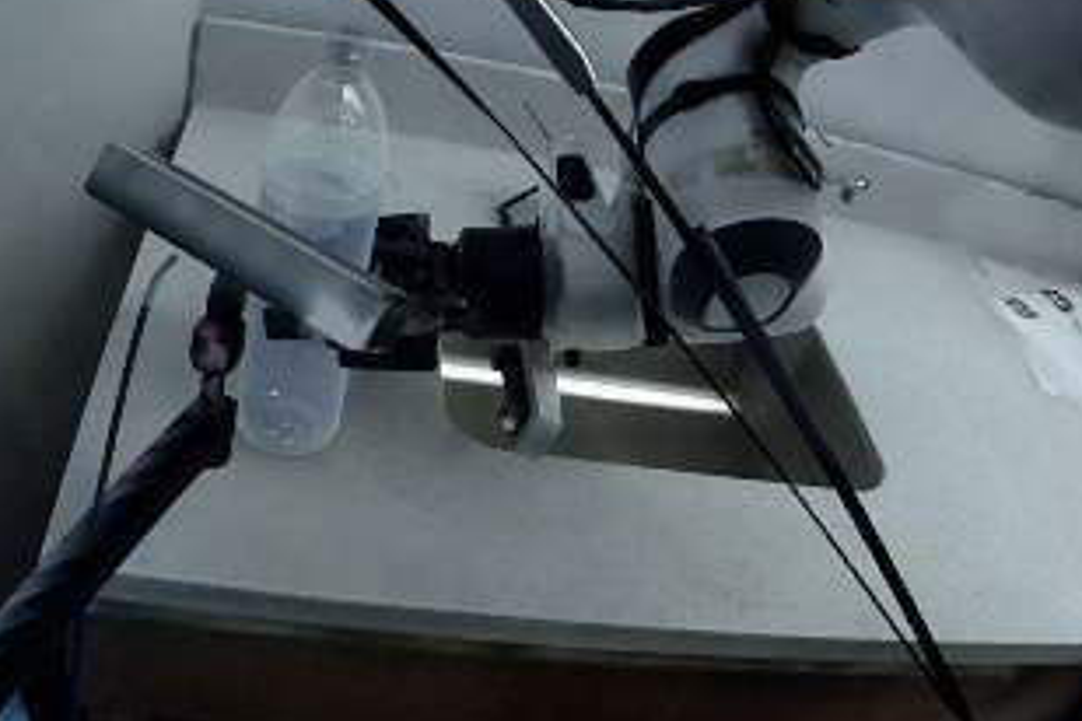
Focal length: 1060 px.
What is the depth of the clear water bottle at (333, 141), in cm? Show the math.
Actual size ≈ 6.6 cm
Edge pixels: (270, 131), (387, 151)
Apparent size = √((387 - 270)² + (151 - 131)²) = 119 px
Depth = focal length · actual size / apparent size = 1060 · 6.6 / 119 = 58.8 cm
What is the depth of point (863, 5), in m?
0.495
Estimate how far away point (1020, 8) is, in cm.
38.0
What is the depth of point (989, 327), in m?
1.077
